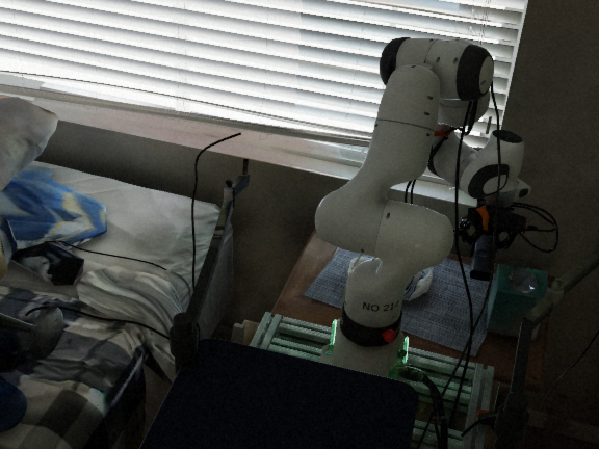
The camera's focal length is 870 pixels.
Depth reading at the point at [135, 376]? A rough figure will do. Spell it out. Answer: six feet
Does the camera see the point at [309, 212] at a greater distance than the point at [334, 387]? True or false? Answer: true
Check if the point at [123, 278] is closer to camera than the point at [214, 237]. True or false? Answer: false
what is distance of the point at [9, 251] to the camera
A rough figure will do. Spell it out. Answer: seven feet
Work out how far the point at [562, 141] is from the camera's viewpoint. A rough figure will do. Spell it out. Answer: seven feet
